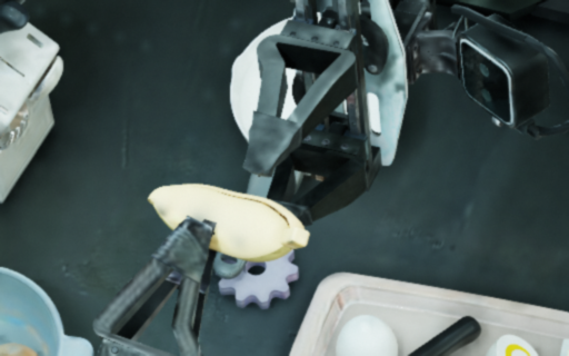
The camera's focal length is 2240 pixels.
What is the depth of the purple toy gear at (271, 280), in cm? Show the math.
Physical size ≈ 5.1 cm
Edges: (223, 294), (298, 273)
Size in pixels = √((298 - 223)² + (294 - 273)²) = 78 px
Depth = focal length × physical size / size in pixels = 2240 × 5.1 / 78 = 146.5 cm
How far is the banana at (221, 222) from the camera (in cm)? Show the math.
Physical size ≈ 8.2 cm
Edges: (154, 205), (306, 245)
Size in pixels = √((306 - 154)² + (245 - 205)²) = 157 px
Depth = focal length × physical size / size in pixels = 2240 × 8.2 / 157 = 117.0 cm
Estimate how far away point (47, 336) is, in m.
1.40
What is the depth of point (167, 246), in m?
1.12
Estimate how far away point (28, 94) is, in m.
1.41
